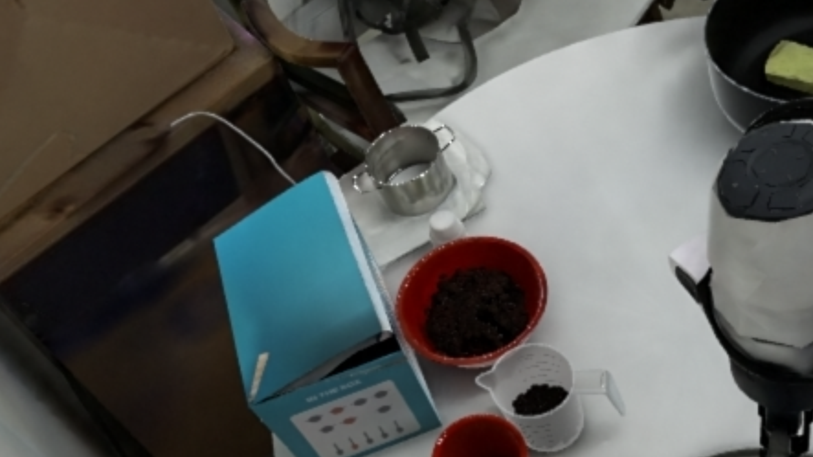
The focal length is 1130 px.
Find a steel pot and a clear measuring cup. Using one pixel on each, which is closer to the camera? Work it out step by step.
Steel pot: at (421, 193), depth ~ 133.8 cm
Clear measuring cup: at (507, 380), depth ~ 113.8 cm
Compare the depths: 113.8 < 133.8
Answer: clear measuring cup
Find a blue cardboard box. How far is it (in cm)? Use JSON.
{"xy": [331, 349], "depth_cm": 107.3}
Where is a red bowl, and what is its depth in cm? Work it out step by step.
Location: (509, 254)
Opposite edges: (396, 301), (546, 301)
Apparent size = 546 - 396 = 150 px
True size ~ 16.2 cm
Distance = focal length * true size / apparent size = 1130 * 16.2 / 150 = 122.0 cm
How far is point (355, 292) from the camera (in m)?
1.097
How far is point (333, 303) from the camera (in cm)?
110.4
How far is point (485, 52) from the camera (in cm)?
181.3
